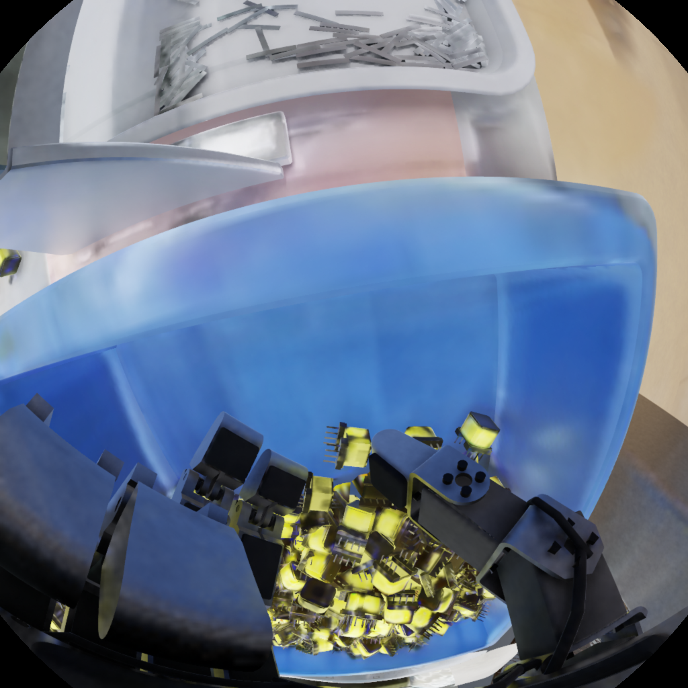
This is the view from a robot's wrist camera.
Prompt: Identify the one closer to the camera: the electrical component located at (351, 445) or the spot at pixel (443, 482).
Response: The spot at pixel (443, 482)

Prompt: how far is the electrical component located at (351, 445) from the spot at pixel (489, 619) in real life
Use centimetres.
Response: Approximately 23.4 cm

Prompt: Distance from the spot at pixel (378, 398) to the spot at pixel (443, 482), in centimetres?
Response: Approximately 6.5 cm

